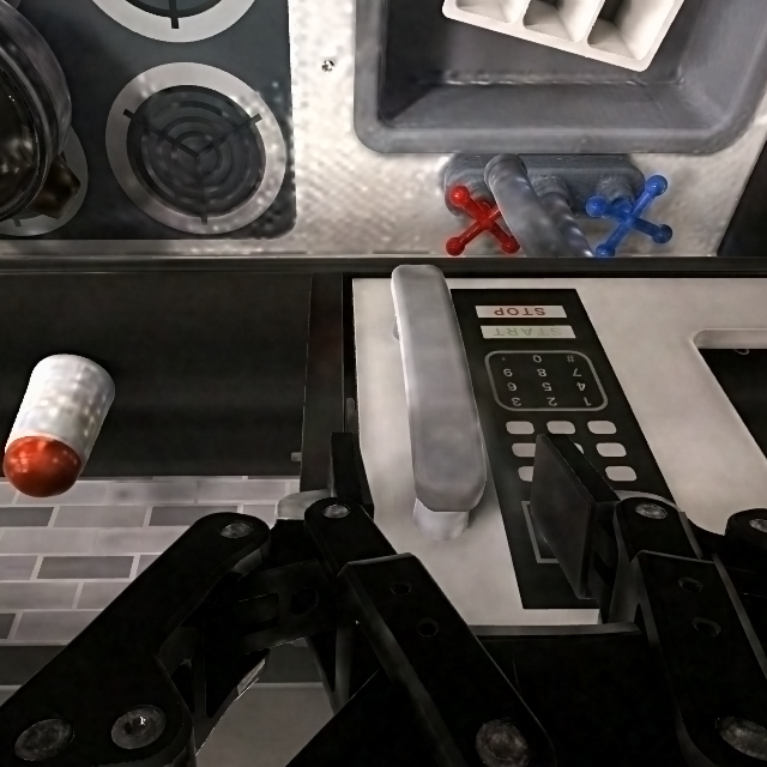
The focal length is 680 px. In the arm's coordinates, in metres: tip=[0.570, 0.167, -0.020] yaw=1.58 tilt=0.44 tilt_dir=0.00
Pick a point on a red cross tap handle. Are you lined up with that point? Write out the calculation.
Red cross tap handle: at (476, 210)
Where the gripper would land: (441, 452)
Error right in the picture ≈ 0.063 m
Error up in the picture ≈ -0.072 m (measured in the arm's xy plane; from this camera angle, the point appears above the landing spot)
Picture right, in the arm's axes = (cos(yaw), sin(yaw)) = (cos(1.58), sin(1.58)) = (-0.009, 1.000)
Picture up, in the arm's axes = (-sin(yaw), cos(yaw)) = (-1.000, -0.009)
Move = error right · picture right + error up · picture up = 0.063 · (-0.009, 1.000) + (-0.072) · (-1.000, -0.009) = (0.071, 0.064) m
Goal = tip + move = (0.570, 0.167) + (0.071, 0.064) = (0.641, 0.231) m
Length of the move = √(0.071² + 0.064²) = 0.096 m
Lined up (within 0.02 m)? 0.096 ≥ 0.02, so no
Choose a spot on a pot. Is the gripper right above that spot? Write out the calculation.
Pot: at (16, 30)
Where the gripper would land: (441, 452)
Error right in the picture ≈ -0.197 m
Error up in the picture ≈ 0.016 m
Picture right, in the arm's axes = (cos(yaw), sin(yaw)) = (cos(1.58), sin(1.58)) = (-0.009, 1.000)
Picture up, in the arm's axes = (-sin(yaw), cos(yaw)) = (-1.000, -0.009)
Move = error right · picture right + error up · picture up = -0.197 · (-0.009, 1.000) + 0.016 · (-1.000, -0.009) = (-0.014, -0.197) m
Goal = tip + move = (0.570, 0.167) + (-0.014, -0.197) = (0.556, -0.030) m
Length of the move = √((-0.014)² + (-0.197)²) = 0.197 m
Lined up (within 0.02 m)? 0.197 ≥ 0.02, so no
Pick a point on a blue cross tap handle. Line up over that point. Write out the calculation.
Blue cross tap handle: at (595, 205)
Where the gripper would land: (441, 452)
Error right in the picture ≈ 0.133 m
Error up in the picture ≈ -0.067 m (measured in the arm's xy plane; from this camera angle, the point appears above the landing spot)
Picture right, in the arm's axes = (cos(yaw), sin(yaw)) = (cos(1.58), sin(1.58)) = (-0.009, 1.000)
Picture up, in the arm's axes = (-sin(yaw), cos(yaw)) = (-1.000, -0.009)
Move = error right · picture right + error up · picture up = 0.133 · (-0.009, 1.000) + (-0.067) · (-1.000, -0.009) = (0.066, 0.134) m
Goal = tip + move = (0.570, 0.167) + (0.066, 0.134) = (0.636, 0.301) m
Length of the move = √(0.066² + 0.134²) = 0.149 m
Lined up before the move (within 0.02 m)? 0.149 ≥ 0.02, so no
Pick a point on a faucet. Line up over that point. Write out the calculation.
Faucet: at (544, 227)
Where the gripper would land: (441, 452)
Error right in the picture ≈ 0.071 m
Error up in the picture ≈ -0.027 m (measured in the arm's xy plane; from this camera angle, the point appears above the landing spot)
Picture right, in the arm's axes = (cos(yaw), sin(yaw)) = (cos(1.58), sin(1.58)) = (-0.009, 1.000)
Picture up, in the arm's axes = (-sin(yaw), cos(yaw)) = (-1.000, -0.009)
Move = error right · picture right + error up · picture up = 0.071 · (-0.009, 1.000) + (-0.027) · (-1.000, -0.009) = (0.026, 0.071) m
Goal = tip + move = (0.570, 0.167) + (0.026, 0.071) = (0.596, 0.238) m
Length of the move = √(0.026² + 0.071²) = 0.076 m
Lined up before the move (within 0.02 m)? 0.076 ≥ 0.02, so no
